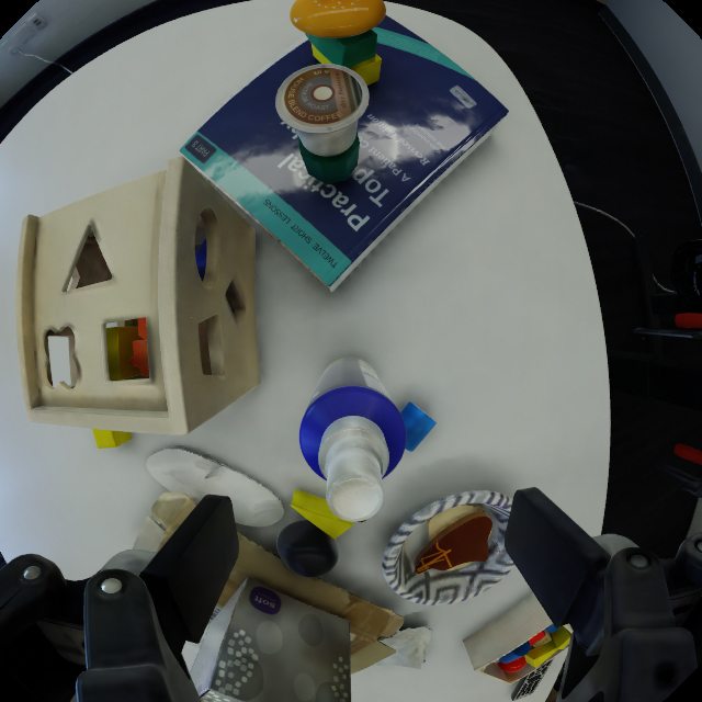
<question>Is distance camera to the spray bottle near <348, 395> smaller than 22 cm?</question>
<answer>yep</answer>
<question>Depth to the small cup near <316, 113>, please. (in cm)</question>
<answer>~13.0 cm</answer>
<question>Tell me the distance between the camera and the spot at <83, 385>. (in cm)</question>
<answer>~14.4 cm</answer>
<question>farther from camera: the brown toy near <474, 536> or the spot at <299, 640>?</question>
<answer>the brown toy near <474, 536></answer>
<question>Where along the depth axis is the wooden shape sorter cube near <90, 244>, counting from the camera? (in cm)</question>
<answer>~19.4 cm</answer>
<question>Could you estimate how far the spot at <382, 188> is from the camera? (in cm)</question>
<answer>~22.2 cm</answer>
